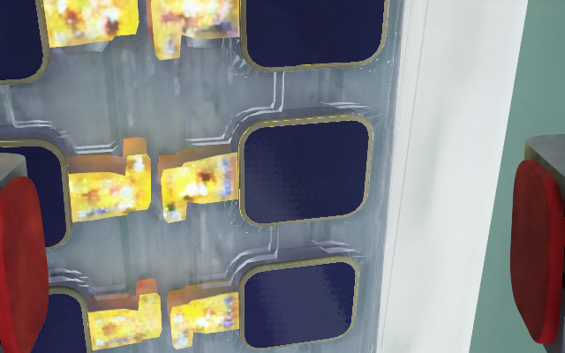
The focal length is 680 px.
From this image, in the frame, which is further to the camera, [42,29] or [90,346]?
[90,346]

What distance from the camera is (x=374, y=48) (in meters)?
0.185

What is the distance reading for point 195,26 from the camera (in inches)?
6.78

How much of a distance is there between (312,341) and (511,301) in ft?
0.279

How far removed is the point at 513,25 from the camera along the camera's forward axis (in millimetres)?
204

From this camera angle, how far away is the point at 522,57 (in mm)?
212

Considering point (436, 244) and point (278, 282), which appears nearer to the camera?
point (278, 282)

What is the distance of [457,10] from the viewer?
19.7 cm

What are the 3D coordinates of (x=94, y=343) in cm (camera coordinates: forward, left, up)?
(21.4, 5.9, -5.3)

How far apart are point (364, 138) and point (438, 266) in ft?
0.233

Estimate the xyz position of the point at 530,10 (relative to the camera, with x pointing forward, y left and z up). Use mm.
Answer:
(204, -75, 50)

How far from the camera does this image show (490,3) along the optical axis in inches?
7.81

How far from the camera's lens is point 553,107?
0.733 feet

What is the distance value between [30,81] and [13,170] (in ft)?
0.146

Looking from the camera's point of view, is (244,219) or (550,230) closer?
(550,230)

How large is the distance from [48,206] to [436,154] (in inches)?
4.73

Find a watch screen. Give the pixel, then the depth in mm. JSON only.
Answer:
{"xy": [324, 295], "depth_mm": 224}

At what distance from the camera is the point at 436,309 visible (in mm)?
254
